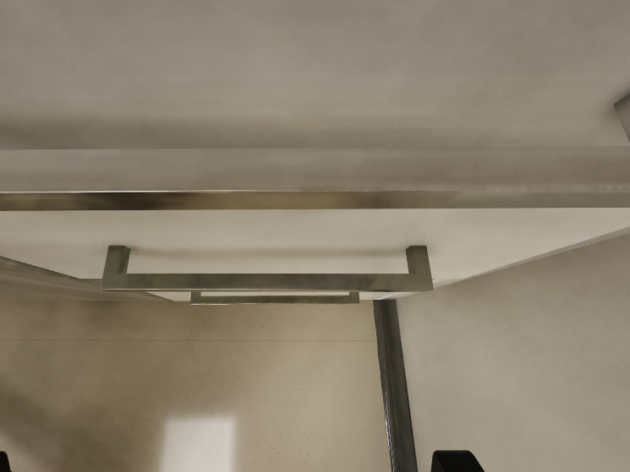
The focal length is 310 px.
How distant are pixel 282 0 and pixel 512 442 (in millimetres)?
478

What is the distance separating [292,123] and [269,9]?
0.125ft

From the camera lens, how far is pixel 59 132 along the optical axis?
92 mm

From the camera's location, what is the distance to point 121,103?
8.2cm

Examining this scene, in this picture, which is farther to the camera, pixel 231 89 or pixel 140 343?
pixel 140 343

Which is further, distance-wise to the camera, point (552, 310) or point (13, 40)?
point (552, 310)

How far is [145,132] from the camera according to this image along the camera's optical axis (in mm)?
95

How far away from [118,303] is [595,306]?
86.5cm

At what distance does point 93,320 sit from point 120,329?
0.244ft

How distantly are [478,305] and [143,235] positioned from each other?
411mm

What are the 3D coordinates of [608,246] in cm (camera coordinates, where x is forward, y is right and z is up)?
(27.5, 22.4, -0.7)

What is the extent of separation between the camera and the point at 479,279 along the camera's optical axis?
43.3cm

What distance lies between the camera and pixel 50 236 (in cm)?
19.0

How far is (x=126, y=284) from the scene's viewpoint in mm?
208

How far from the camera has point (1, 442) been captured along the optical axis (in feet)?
2.085

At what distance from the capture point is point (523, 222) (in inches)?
7.88

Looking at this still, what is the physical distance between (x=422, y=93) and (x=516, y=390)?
1.308 feet

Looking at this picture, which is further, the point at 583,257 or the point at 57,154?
the point at 583,257

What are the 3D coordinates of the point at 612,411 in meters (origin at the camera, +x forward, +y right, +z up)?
(0.279, 0.224, -0.133)

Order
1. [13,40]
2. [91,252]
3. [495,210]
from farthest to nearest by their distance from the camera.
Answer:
[91,252] → [495,210] → [13,40]

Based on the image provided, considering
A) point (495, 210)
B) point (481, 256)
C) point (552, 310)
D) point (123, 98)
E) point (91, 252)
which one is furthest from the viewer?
point (552, 310)

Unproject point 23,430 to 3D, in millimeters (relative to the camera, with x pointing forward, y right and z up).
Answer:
(647, -657, -433)

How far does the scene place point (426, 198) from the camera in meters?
0.078
